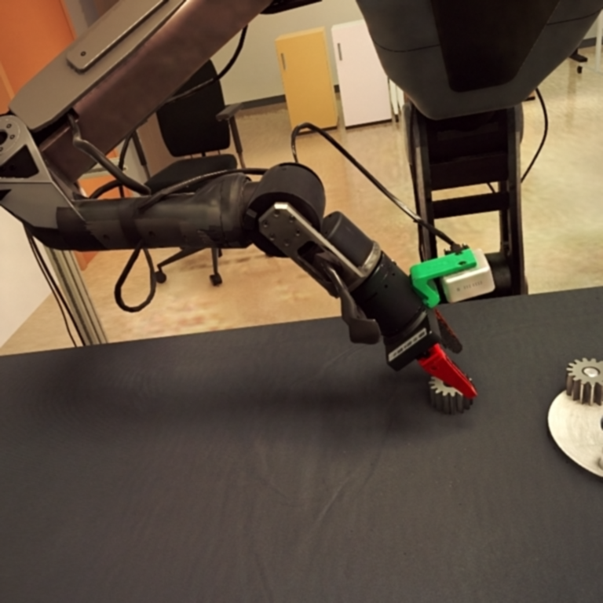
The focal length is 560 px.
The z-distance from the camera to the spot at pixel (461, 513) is 0.46 m.
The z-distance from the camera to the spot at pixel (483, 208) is 0.96 m.
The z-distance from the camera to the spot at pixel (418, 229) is 1.02 m.
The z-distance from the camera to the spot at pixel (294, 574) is 0.44 m.
